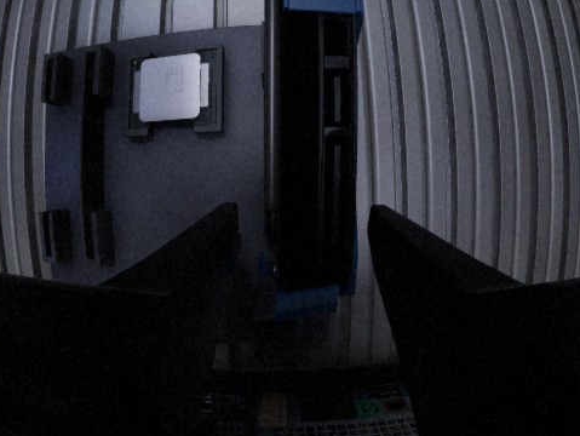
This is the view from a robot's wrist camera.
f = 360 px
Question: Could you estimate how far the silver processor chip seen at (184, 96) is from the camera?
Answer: Roughly 8.2 in from the viewpoint.

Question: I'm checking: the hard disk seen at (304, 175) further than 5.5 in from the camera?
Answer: No.

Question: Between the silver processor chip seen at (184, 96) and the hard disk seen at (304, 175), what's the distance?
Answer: They're about 6.1 in apart.

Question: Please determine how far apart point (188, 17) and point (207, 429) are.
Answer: It's about 11.6 in.

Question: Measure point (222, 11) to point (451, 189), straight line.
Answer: Around 8.5 in, point to point.

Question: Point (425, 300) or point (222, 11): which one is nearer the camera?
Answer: That's point (425, 300).

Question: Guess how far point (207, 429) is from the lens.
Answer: 8.9 in or so.

